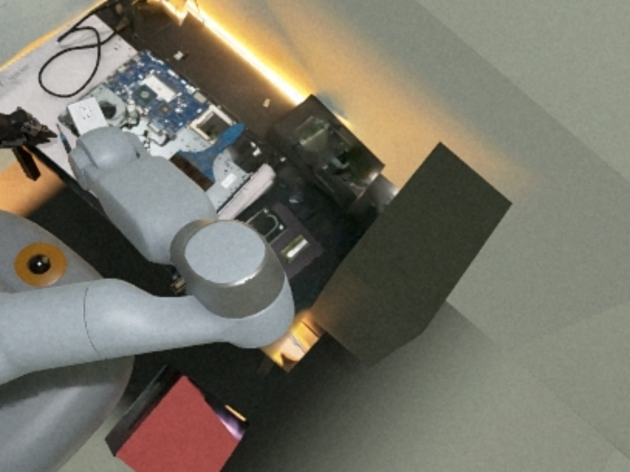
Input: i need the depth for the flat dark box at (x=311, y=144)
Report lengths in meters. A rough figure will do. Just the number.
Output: 1.4
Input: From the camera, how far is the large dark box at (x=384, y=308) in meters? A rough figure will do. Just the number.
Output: 1.0
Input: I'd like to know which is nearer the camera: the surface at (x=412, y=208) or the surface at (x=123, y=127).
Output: surface at (x=412, y=208)
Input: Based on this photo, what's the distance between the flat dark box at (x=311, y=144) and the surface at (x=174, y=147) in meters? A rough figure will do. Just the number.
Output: 0.3
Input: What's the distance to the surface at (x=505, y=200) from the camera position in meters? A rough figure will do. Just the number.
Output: 1.1
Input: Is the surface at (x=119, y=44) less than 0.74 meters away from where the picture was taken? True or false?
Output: False.
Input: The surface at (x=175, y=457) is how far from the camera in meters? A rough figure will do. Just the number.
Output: 1.4
